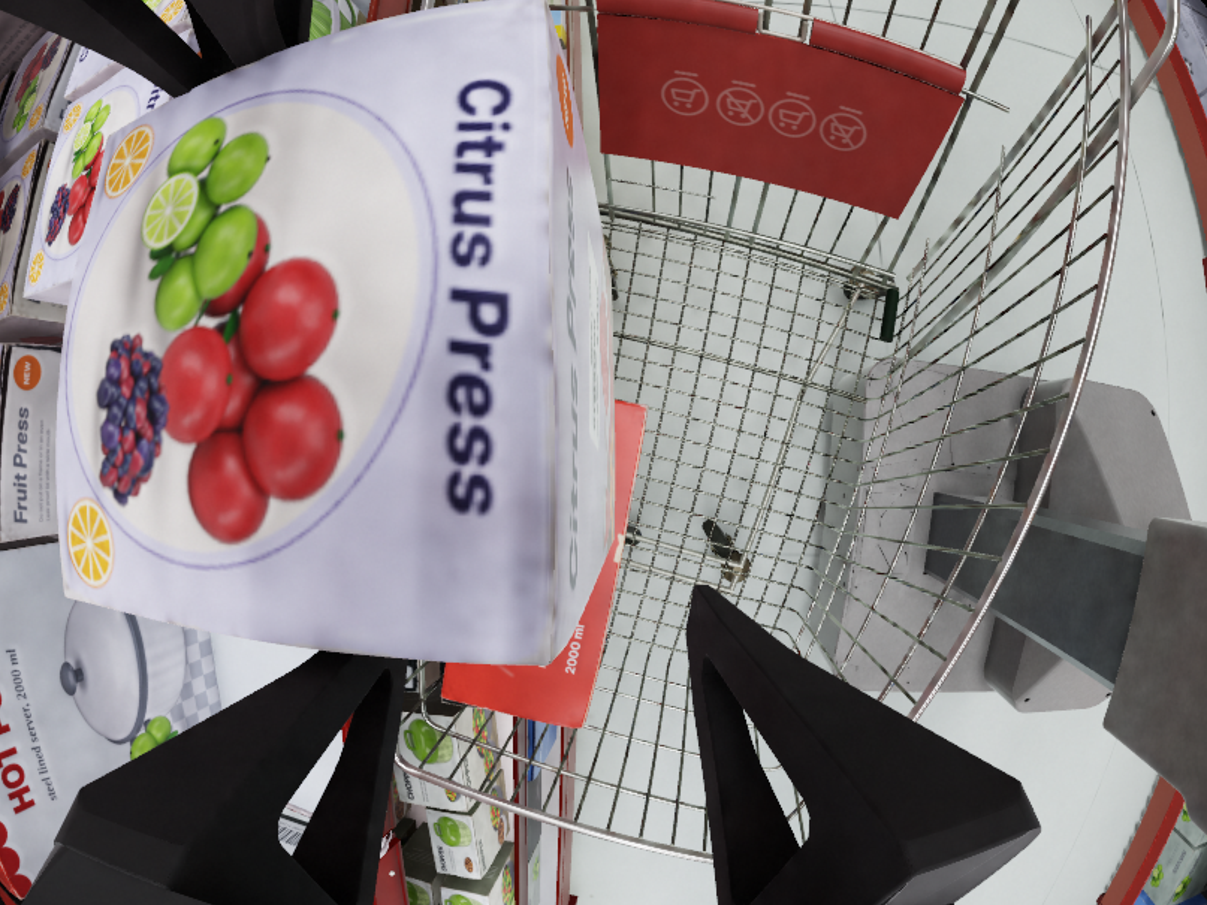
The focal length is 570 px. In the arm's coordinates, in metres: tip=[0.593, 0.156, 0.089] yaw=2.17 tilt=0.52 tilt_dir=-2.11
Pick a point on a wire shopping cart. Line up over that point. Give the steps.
Wire shopping cart: pixel (875, 118)
Spot straight below the gripper: (576, 579)
Offset right in the image: about 0.185 m
Offset up in the image: about 0.276 m
Image right, in the arm's axes = (cos(yaw), sin(yaw)) = (cos(2.17), sin(2.17)) = (-0.564, 0.826)
Image up, in the arm's axes = (-sin(yaw), cos(yaw)) = (-0.826, -0.564)
Move = offset right * image right + offset up * image up = 0.185 * (-0.564, 0.826) + 0.276 * (-0.826, -0.564) = (-0.332, -0.003) m
Goal = tip + move = (0.593, 0.156) + (-0.332, -0.003) = (0.261, 0.153) m
Length of the move = sqrt((-0.332)^2 + (-0.003)^2) = 0.332 m
Lined up before the move (within 0.02 m)? 0.332 >= 0.02, so no
